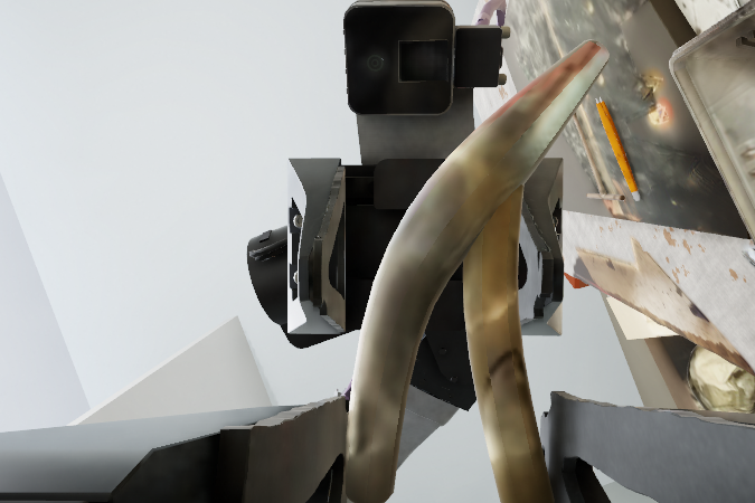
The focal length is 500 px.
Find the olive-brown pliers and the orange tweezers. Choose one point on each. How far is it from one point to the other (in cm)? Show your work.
Olive-brown pliers: at (477, 219), depth ≈ 8.5 cm
Orange tweezers: at (624, 167), depth ≈ 45.9 cm
Offset in the image plane ≈ 19.8 cm
Depth offset = 45.9 - 8.5 = 37.4 cm
Total distance = sqrt(offset in the image plane^2 + depth offset^2) = sqrt(19.8^2 + 37.4^2) = 42.3 cm
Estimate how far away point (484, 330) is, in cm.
8.7
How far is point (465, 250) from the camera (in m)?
0.088
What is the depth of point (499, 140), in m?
0.085
